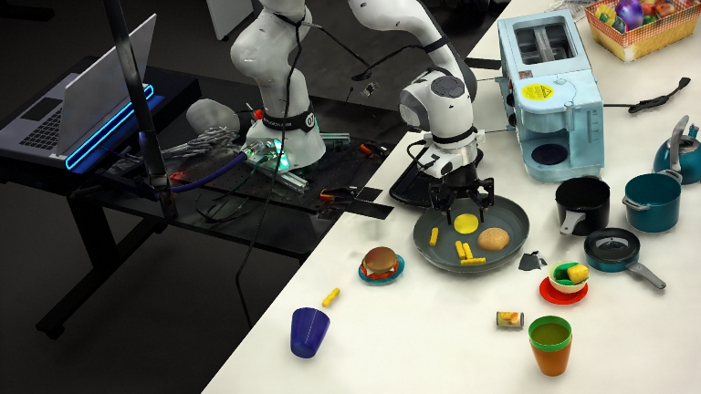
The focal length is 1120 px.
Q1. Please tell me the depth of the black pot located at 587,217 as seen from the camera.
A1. 2.34 m

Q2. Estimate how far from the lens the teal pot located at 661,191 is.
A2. 2.41 m

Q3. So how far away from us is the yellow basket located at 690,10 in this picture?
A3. 2.89 m

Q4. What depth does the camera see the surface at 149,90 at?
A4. 3.11 m

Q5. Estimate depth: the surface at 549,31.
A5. 2.79 m

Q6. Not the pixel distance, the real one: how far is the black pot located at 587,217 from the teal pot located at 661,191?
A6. 0.19 m

